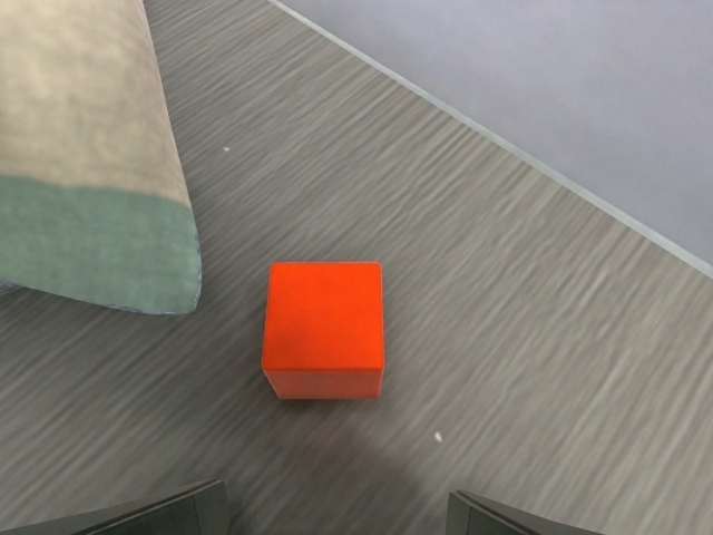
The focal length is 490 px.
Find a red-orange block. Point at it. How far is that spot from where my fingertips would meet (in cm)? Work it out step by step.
Where the fingertips would meet: pixel (329, 487), depth ≈ 9.7 cm
Red-orange block: pixel (335, 301), depth ≈ 10.8 cm
Forward = object depth - fingertip depth = 10.8 - 9.7 = 1.1 cm
Right of the fingertips ≈ 0.1 cm
Down from the fingertips ≈ -3.6 cm
Straight-line distance = sqrt(forward^2 + right^2 + down^2) = sqrt(1.1^2 + 0.1^2 + (-3.6)^2) = 3.8 cm
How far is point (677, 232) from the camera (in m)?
0.19
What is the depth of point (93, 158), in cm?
6.1
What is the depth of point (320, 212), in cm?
15.0
